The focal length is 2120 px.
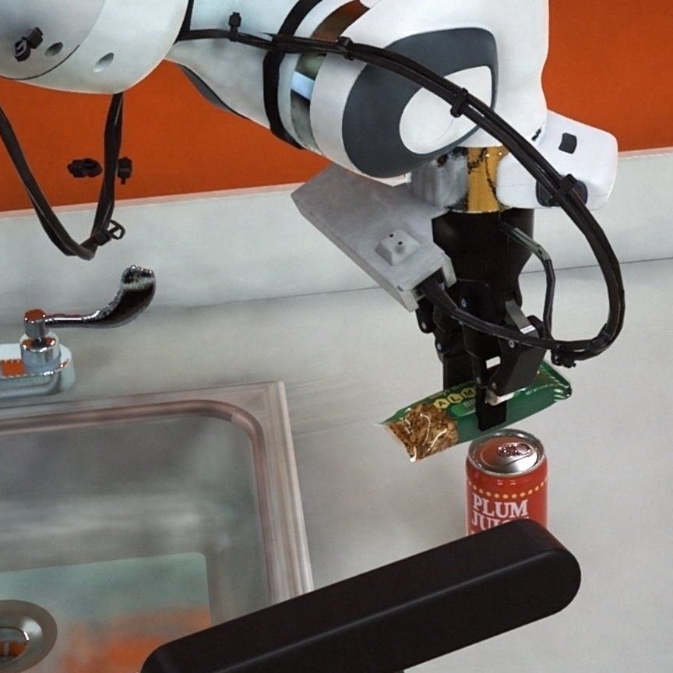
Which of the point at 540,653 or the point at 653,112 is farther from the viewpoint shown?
the point at 653,112

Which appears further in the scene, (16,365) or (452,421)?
(16,365)

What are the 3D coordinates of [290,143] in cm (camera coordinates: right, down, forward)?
(-2.7, -11.3, 124.2)

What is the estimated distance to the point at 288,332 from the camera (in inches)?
70.39

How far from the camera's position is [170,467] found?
5.676 feet

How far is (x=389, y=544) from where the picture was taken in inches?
60.88

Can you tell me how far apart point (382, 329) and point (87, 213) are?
26.4cm

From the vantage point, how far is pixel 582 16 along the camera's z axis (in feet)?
5.68

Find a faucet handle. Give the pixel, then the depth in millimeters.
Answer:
(136,284), 1684 millimeters

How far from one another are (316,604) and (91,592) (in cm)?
90.4

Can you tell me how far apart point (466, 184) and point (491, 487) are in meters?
0.25

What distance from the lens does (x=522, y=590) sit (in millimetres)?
821

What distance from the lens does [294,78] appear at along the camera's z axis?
120.8 centimetres

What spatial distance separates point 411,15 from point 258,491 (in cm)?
52.1

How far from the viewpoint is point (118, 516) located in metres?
1.74

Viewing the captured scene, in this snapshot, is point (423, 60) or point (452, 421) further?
point (452, 421)

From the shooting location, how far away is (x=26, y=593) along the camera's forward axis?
1695 millimetres

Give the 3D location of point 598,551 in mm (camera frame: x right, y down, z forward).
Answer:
(189, 154, 1528)
